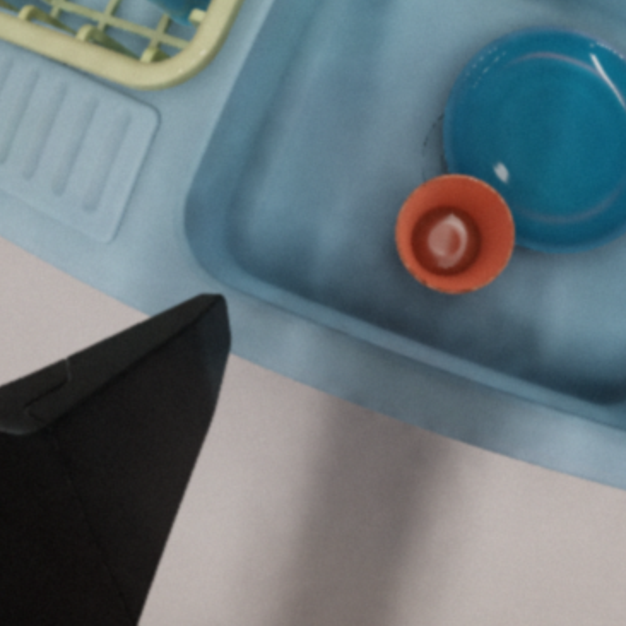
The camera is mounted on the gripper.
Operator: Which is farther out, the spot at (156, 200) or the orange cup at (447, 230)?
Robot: the orange cup at (447, 230)
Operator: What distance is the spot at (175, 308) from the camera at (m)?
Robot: 0.102 metres
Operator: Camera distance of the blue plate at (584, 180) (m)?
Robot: 0.251 metres
